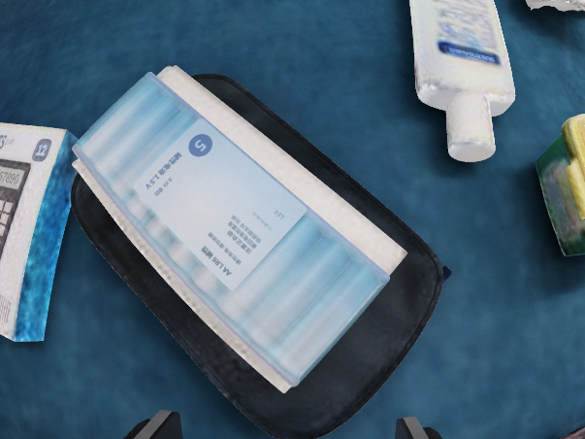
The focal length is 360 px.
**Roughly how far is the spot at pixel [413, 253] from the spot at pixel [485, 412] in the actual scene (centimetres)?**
12.0

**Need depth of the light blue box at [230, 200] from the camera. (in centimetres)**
13.5

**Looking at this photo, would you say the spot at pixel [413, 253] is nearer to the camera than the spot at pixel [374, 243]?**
no

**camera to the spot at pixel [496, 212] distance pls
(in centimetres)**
20.9

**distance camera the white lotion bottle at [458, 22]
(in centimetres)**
21.0

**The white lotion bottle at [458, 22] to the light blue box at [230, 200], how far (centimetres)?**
20.8

